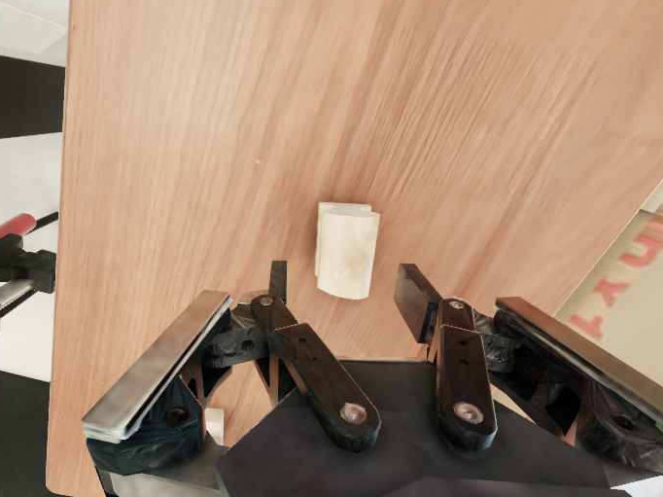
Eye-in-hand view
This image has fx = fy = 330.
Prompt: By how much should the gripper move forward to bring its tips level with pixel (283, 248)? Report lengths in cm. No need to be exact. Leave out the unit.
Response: 5

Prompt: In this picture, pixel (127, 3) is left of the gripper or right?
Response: left

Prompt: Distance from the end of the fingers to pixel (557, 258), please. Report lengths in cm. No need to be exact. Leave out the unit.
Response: 16

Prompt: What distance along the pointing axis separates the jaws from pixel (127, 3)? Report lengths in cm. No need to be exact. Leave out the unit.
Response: 5

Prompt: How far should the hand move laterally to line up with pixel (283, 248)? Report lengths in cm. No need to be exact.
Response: 3 left

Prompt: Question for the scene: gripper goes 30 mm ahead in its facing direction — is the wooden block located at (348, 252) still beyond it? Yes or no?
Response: no

